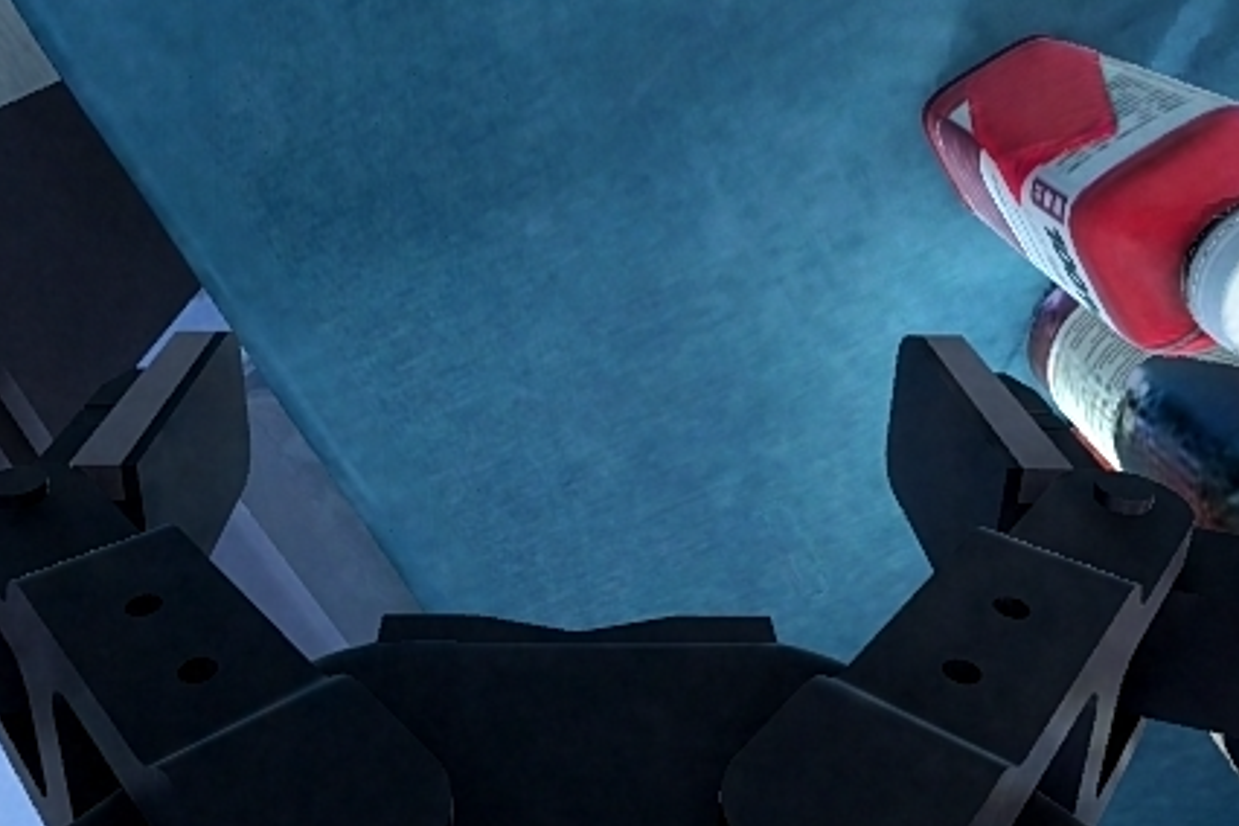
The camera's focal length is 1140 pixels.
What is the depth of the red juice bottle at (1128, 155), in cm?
34.6
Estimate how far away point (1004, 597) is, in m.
0.082
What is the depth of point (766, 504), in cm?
50.4
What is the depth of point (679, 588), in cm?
51.9
